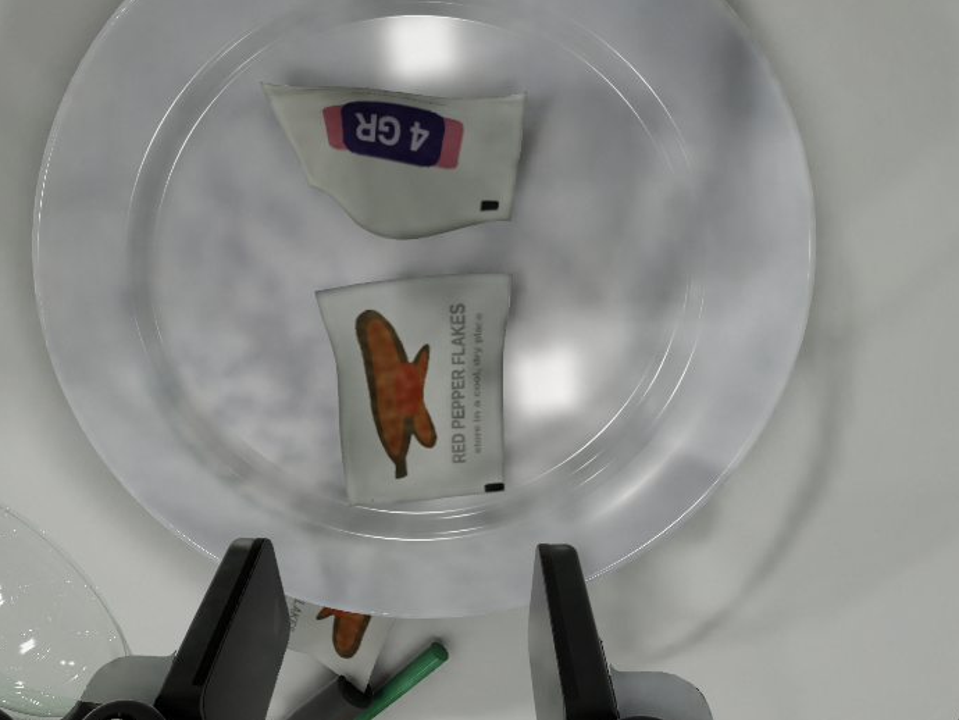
what sideways move puts the gripper in line with the white plate @ [683, 170]?
Answer: I'd say 58 mm to the right.
With 100 mm more along my pointing direction, would I still be short of the white plate @ [683, 170]? Reply YES or NO.
Answer: NO
In image space from the wrist cam, does the gripper go up or down toward the white plate @ [683, 170]?
Answer: Up, toward the white plate @ [683, 170].
Along the tool's pointing axis, how far past the tip is the pepper packet @ [413, 439]?
Answer: Still 54 mm.
